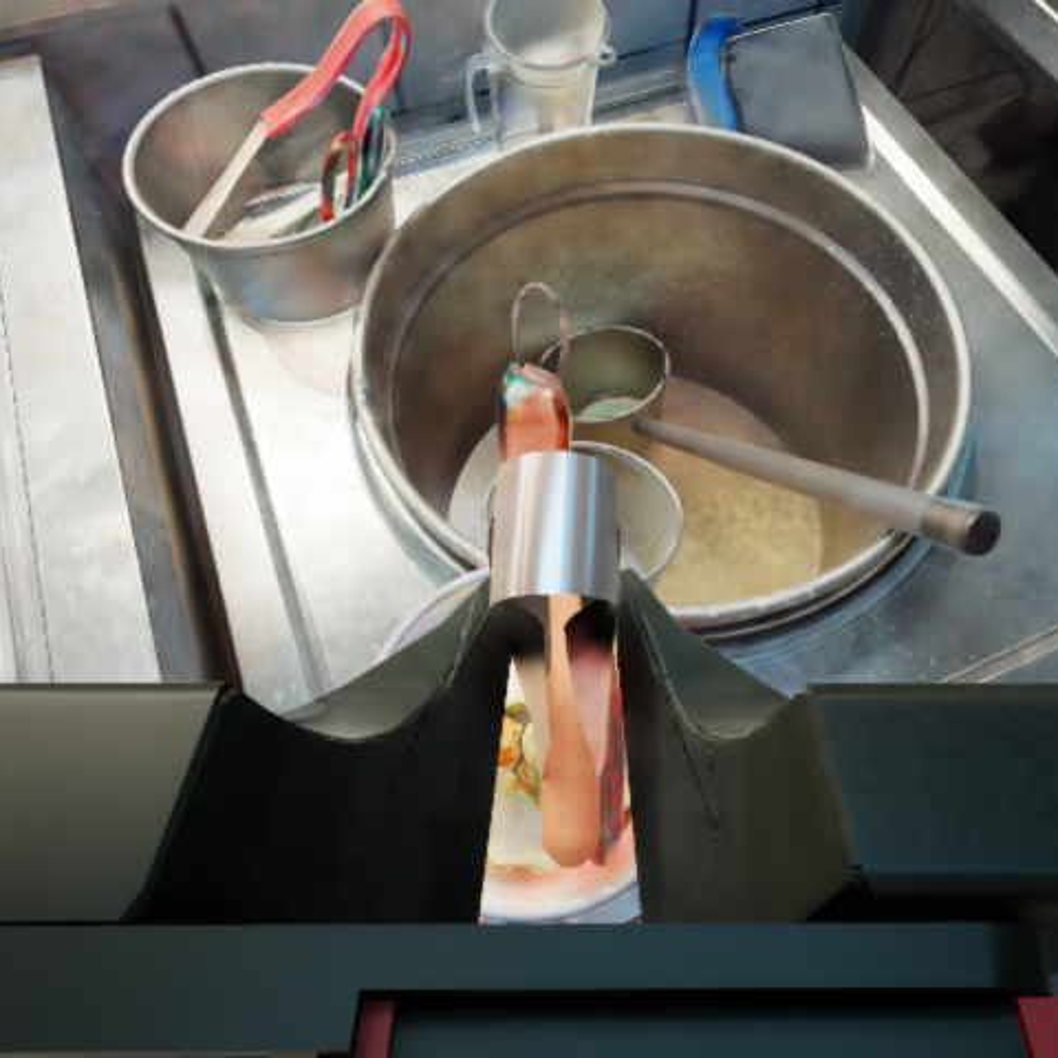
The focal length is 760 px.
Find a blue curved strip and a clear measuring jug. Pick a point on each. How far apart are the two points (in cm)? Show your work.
Blue curved strip: pixel (710, 111), depth: about 62.3 cm
Clear measuring jug: pixel (560, 67), depth: about 53.4 cm
Gap in the image plane: about 12.1 cm
Depth gap = 62.3 - 53.4 = 8.9 cm
Total distance = sqrt(gap in the image plane^2 + depth gap^2) = sqrt(12.1^2 + 8.9^2) = 15.0 cm
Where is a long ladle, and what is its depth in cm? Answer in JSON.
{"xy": [594, 378], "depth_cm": 83.7}
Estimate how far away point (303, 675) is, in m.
0.44
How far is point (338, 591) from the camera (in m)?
0.47
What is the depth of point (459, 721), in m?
0.10
